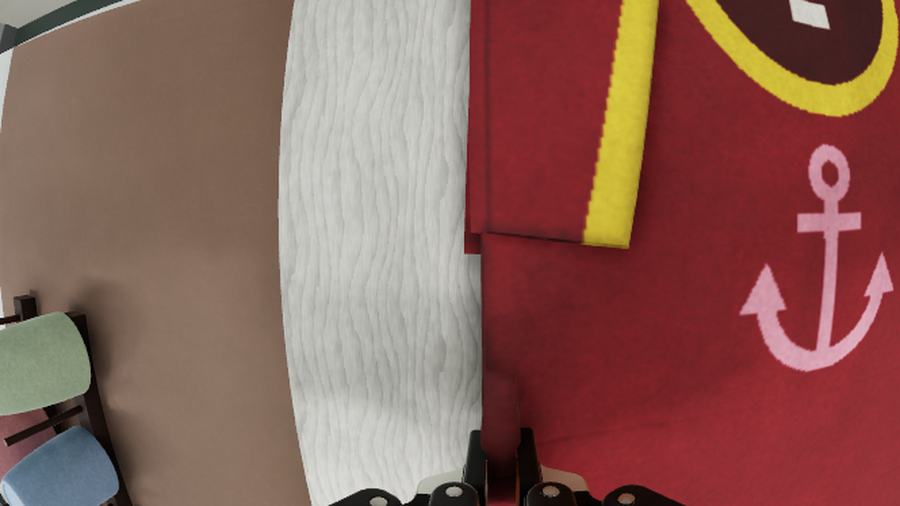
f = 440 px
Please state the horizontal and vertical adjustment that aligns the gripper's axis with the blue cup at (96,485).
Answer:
35.6 cm to the left; 16.3 cm down
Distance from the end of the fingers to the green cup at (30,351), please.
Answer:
roughly 36.4 cm
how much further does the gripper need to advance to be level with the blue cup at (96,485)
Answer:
roughly 7.6 cm
